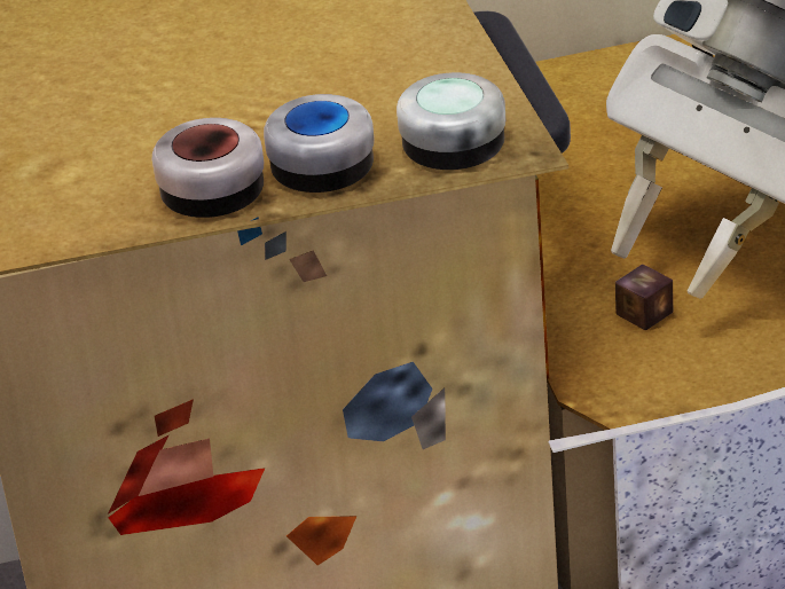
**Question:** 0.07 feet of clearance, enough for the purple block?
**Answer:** No.

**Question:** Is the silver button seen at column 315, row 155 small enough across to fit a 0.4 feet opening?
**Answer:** Yes.

